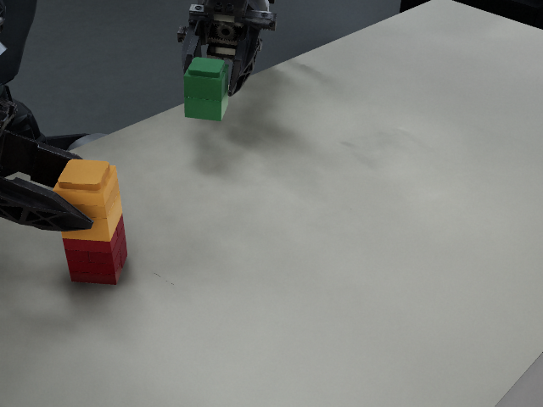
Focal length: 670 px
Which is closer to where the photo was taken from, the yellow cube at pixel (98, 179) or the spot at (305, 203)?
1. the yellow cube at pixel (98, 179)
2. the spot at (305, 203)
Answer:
1
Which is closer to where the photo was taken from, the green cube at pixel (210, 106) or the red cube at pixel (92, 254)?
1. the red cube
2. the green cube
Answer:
1
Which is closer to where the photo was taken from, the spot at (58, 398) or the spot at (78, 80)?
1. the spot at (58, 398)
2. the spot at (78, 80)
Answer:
1
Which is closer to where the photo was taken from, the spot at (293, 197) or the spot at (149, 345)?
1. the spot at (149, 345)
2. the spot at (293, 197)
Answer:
1
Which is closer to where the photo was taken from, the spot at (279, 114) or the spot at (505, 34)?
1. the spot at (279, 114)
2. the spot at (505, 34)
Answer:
1
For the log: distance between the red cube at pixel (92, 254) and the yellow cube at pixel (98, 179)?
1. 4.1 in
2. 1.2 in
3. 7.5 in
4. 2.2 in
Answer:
4
